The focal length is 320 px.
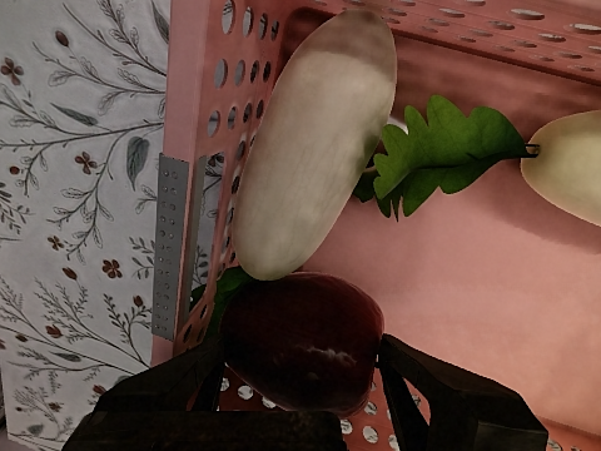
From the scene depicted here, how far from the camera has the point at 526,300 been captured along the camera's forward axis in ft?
0.625

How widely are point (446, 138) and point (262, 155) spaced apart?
7.2 centimetres

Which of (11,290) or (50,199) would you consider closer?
(50,199)

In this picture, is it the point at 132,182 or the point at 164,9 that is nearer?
the point at 164,9

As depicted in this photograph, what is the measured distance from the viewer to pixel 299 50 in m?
0.122

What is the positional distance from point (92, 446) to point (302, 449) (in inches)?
2.04

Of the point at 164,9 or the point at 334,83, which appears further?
the point at 164,9

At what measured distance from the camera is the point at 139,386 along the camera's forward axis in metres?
0.096

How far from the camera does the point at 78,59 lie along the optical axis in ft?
0.576

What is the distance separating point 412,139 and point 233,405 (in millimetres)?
164

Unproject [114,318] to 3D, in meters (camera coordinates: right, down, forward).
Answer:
(-0.151, 0.076, 0.257)

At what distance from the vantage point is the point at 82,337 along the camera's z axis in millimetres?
273

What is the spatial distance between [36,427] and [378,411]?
389 mm

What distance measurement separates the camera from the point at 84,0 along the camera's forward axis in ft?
0.534

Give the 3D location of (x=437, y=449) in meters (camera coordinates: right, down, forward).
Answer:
(0.044, 0.072, 0.106)

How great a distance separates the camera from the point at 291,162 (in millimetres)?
126

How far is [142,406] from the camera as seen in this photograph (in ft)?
0.286
